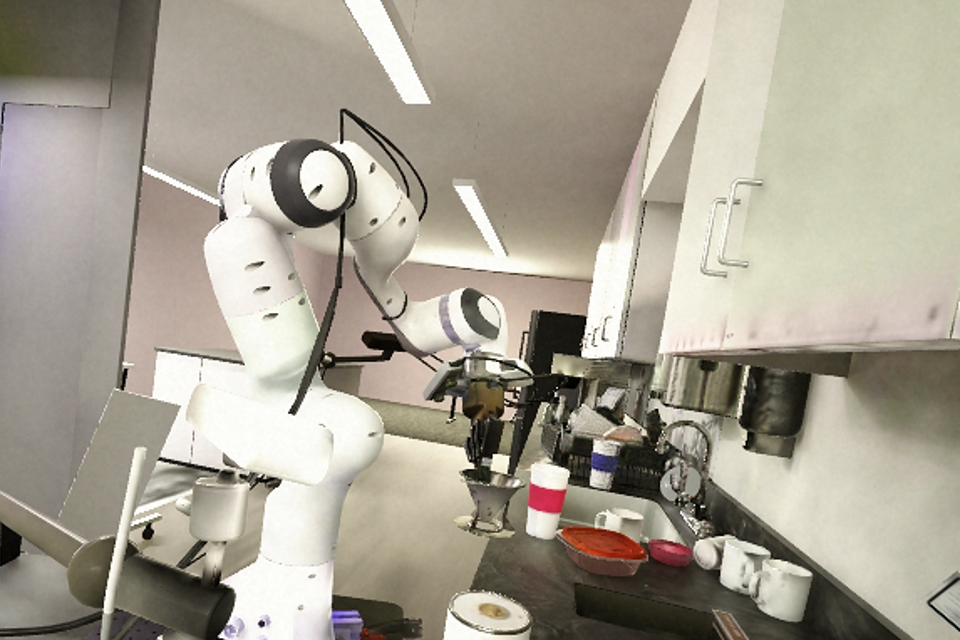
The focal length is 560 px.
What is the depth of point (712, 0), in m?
1.206
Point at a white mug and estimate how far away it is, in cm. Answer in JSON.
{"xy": [791, 597], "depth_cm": 101.9}
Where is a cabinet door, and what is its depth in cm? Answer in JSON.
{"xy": [696, 294], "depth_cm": 91.4}
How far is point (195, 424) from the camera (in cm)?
33.0
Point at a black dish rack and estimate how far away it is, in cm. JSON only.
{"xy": [600, 426], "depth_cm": 210.0}
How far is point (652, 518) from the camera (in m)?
1.848
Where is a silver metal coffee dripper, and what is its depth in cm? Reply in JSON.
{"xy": [490, 496], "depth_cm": 86.9}
